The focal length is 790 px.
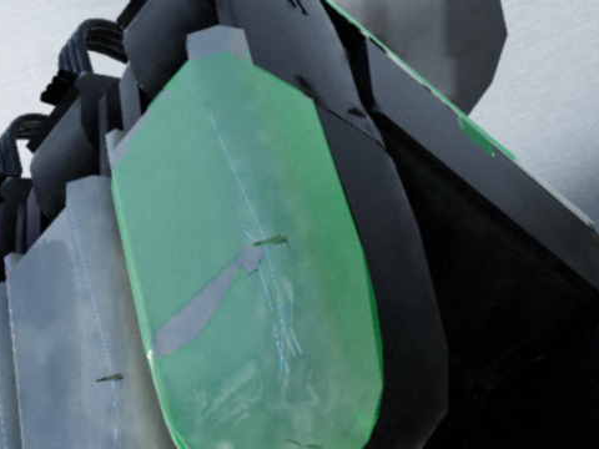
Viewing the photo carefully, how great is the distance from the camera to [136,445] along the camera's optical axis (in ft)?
0.181

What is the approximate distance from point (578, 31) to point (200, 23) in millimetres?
306

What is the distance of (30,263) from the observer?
0.229 ft

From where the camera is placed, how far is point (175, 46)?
0.066 meters

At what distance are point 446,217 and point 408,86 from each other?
0.051ft

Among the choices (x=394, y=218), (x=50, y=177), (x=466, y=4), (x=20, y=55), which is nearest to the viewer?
(x=394, y=218)

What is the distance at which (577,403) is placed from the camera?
0.069 metres

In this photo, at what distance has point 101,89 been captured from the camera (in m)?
0.082

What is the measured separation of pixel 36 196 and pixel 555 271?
53 millimetres

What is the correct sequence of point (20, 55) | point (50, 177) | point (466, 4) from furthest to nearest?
point (20, 55) → point (466, 4) → point (50, 177)

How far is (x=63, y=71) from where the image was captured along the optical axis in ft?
0.286

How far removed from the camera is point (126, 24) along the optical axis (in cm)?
7.3

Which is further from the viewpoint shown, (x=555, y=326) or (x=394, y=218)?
(x=555, y=326)

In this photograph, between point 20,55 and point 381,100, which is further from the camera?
point 20,55

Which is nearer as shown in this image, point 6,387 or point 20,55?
point 6,387

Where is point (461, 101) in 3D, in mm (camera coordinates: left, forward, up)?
(-46, 228, 35)

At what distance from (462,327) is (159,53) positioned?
40 mm

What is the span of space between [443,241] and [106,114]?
0.035 m

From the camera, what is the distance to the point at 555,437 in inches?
2.67

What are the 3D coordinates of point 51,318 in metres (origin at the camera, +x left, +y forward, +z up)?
(0.020, 0.064, -0.008)

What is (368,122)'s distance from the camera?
6.5cm

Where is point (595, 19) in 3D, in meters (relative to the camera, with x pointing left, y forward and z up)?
(-0.125, 0.334, 0.086)
